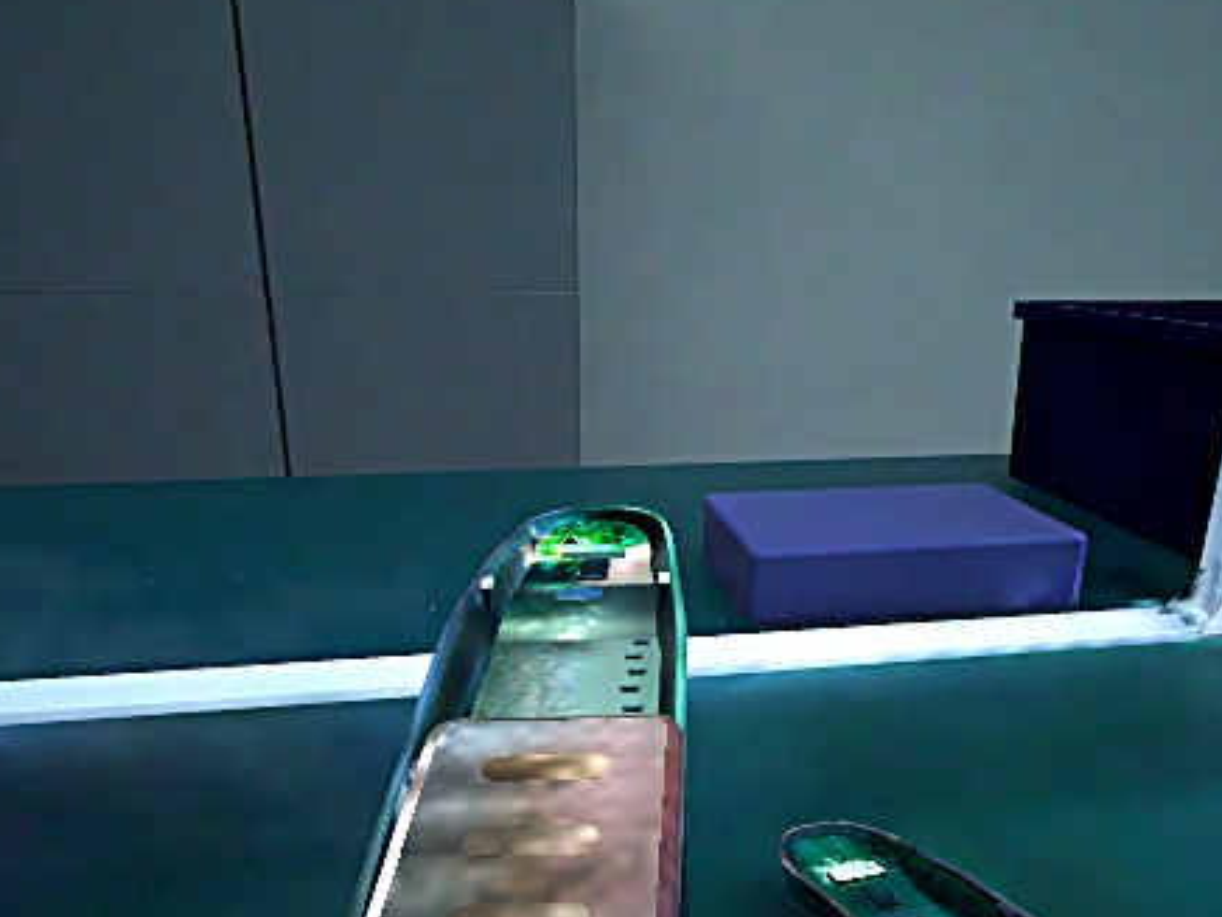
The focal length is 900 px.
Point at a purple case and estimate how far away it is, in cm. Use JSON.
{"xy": [993, 551], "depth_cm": 49.3}
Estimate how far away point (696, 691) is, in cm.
42.3
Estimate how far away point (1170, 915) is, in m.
0.29
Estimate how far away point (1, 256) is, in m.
0.93
